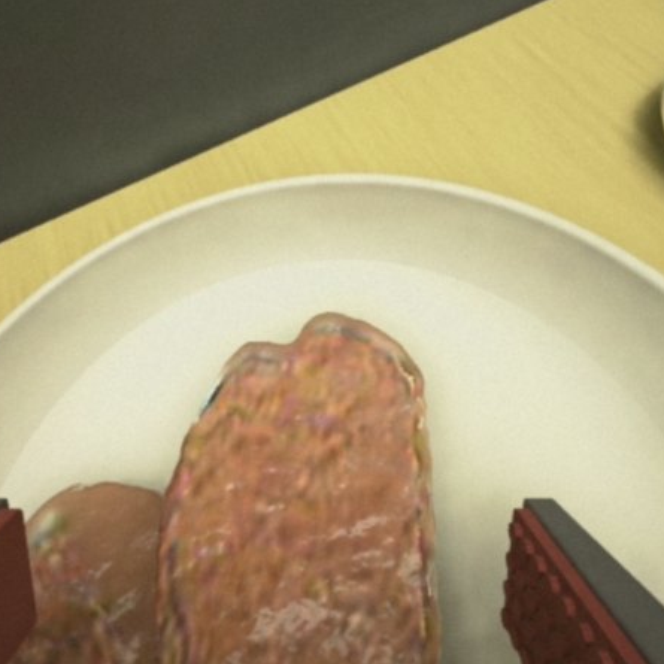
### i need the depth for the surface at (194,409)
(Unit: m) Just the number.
0.146

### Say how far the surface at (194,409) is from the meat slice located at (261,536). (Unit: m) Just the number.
0.051

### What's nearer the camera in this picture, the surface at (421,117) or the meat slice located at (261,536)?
meat slice located at (261,536)

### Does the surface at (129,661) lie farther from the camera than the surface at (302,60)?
no

